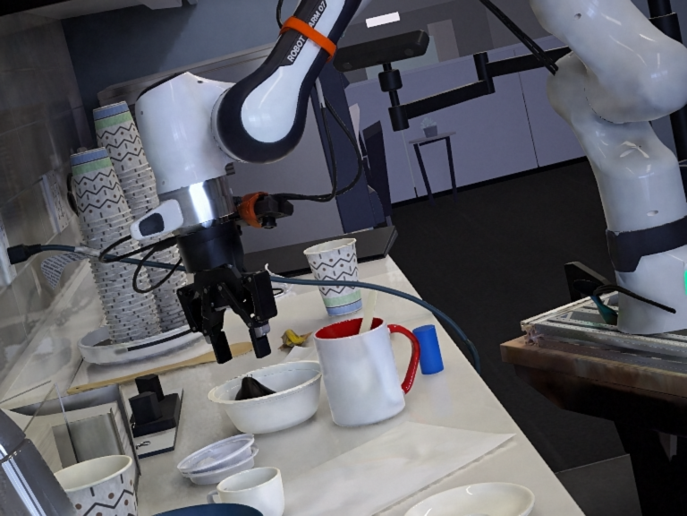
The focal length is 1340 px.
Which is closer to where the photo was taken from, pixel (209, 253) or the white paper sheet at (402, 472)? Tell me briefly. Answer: the white paper sheet at (402, 472)
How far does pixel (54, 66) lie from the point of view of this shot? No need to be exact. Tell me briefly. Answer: About 3.1 metres.
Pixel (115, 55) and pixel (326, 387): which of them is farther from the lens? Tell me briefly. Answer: The more distant is pixel (115, 55).
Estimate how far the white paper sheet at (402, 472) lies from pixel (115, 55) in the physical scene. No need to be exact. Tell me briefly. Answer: Just about 2.3 metres.
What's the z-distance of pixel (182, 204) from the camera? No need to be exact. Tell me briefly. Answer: Close to 1.6 metres.
